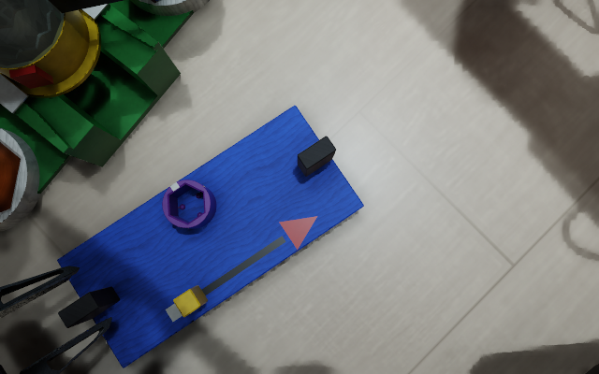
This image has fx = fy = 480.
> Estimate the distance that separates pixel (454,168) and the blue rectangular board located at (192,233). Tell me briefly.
About 0.241 m, straight-line.
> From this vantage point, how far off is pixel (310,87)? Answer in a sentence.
It's about 0.446 m away.
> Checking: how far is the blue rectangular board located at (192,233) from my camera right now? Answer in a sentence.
The camera is 0.403 m from the blue rectangular board located at (192,233).
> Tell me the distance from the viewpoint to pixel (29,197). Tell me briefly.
About 0.418 m.
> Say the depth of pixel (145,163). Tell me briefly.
Approximately 0.438 m.
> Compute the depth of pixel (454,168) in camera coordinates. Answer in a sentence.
It's roughly 0.438 m from the lens.
